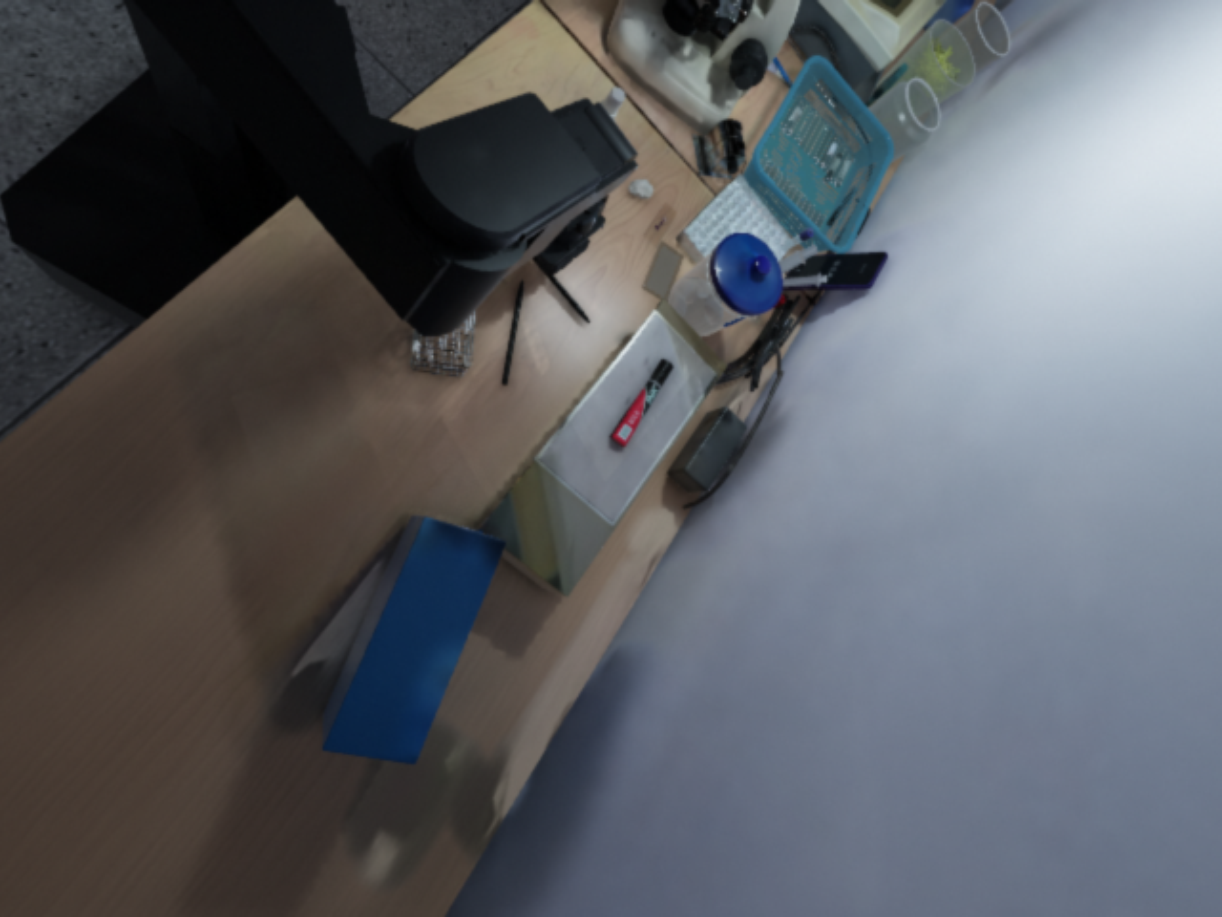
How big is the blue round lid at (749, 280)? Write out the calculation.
Actual size: about 11.2 cm
Edge pixels: (727, 236), (765, 312)
Size in pixels = sqrt((765 - 727)^2 + (312 - 236)^2) = 85 px
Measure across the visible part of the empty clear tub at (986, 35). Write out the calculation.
Actual size: about 10.2 cm
Edge pixels: (971, 9), (996, 58)
Size in pixels = sqrt((996 - 971)^2 + (58 - 9)^2) = 55 px
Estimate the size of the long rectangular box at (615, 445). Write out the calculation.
Actual size: about 39.5 cm
Edge pixels: (517, 568), (702, 338)
Size in pixels = sqrt((702 - 517)^2 + (568 - 338)^2) = 295 px
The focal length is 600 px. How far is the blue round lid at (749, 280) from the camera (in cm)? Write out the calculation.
Depth = focal length * actual size / size in pixels = 600 * 11.2 / 85 = 79.1 cm
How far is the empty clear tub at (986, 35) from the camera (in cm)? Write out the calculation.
Depth = focal length * actual size / size in pixels = 600 * 10.2 / 55 = 111.3 cm
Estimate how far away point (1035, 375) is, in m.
0.532
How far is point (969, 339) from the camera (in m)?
0.644
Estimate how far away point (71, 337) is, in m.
1.322
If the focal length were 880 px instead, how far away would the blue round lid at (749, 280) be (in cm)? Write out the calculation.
Depth = focal length * actual size / size in pixels = 880 * 11.2 / 85 = 116.0 cm
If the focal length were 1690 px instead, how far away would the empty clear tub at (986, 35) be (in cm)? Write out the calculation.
Depth = focal length * actual size / size in pixels = 1690 * 10.2 / 55 = 313.4 cm
